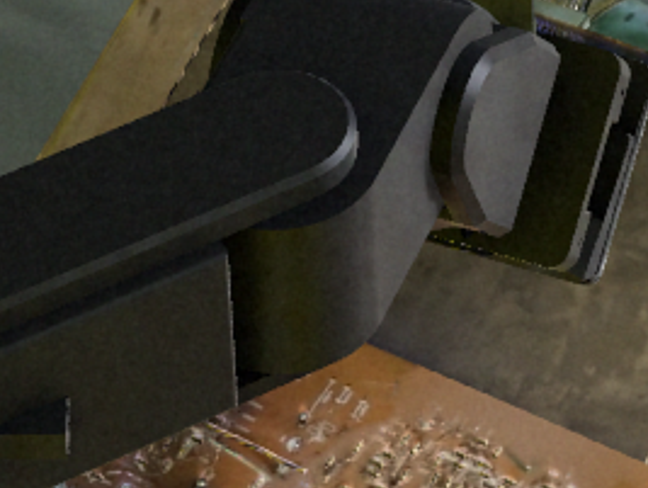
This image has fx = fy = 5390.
<question>What's the range from the camera to the surface at (493, 166)?</question>
<answer>1.50 m.</answer>
<question>What's the range from the camera to the surface at (178, 387)?</question>
<answer>1.43 m.</answer>
<question>What's the range from the camera to the surface at (217, 168)?</question>
<answer>1.41 m.</answer>
